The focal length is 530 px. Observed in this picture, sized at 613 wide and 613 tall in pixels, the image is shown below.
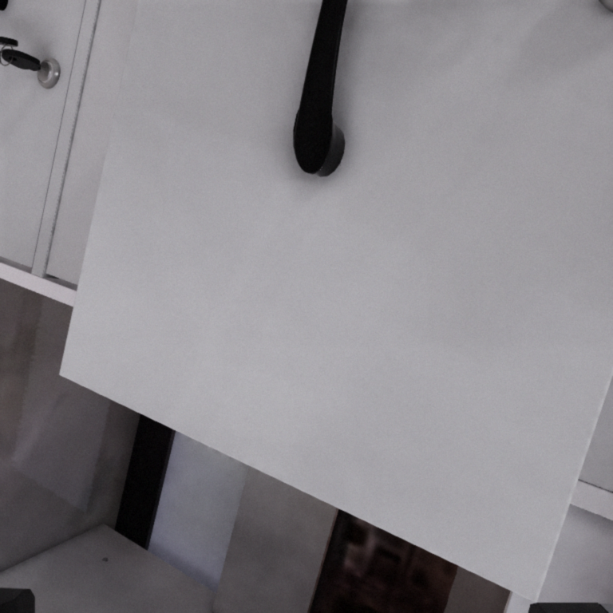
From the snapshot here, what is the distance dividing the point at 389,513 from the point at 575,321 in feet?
0.229

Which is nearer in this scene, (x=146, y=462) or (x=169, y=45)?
(x=169, y=45)

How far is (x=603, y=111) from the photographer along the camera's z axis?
0.407 ft

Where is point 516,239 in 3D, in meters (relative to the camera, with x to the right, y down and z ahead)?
(0.052, -0.016, 0.132)

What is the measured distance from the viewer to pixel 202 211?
0.564ft

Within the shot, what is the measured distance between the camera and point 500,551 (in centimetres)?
13.3

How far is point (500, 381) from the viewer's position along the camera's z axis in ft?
0.437

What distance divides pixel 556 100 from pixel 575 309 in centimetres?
5.0

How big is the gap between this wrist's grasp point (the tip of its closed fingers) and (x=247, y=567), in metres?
0.810

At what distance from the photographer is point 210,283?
0.559ft

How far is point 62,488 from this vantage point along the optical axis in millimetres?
874

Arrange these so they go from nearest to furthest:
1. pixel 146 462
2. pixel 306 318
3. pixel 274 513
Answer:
pixel 306 318, pixel 274 513, pixel 146 462

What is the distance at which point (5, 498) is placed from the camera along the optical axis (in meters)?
0.778

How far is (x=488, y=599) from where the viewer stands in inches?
25.98

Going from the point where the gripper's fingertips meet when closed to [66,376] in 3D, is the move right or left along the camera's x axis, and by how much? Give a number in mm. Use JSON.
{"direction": "left", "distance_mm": 85}

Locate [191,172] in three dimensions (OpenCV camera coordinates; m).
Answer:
(-0.037, -0.044, 0.174)

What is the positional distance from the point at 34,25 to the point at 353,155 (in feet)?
1.275

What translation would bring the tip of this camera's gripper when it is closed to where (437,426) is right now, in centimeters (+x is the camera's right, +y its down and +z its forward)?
(3.8, -2.1, 5.4)

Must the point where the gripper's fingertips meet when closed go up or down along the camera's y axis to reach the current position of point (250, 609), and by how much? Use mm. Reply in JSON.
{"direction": "down", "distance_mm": 407}

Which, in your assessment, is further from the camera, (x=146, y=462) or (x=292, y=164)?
(x=146, y=462)

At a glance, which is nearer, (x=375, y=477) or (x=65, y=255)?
(x=375, y=477)

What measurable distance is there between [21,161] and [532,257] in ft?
1.364

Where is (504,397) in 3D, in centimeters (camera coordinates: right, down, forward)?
(4.9, 2.3, 13.3)

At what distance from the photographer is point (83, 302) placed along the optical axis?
0.194m

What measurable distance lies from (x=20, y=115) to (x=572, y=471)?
45.4 cm

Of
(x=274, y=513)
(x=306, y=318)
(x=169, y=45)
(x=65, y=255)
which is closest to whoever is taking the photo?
(x=306, y=318)

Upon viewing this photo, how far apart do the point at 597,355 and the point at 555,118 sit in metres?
0.057
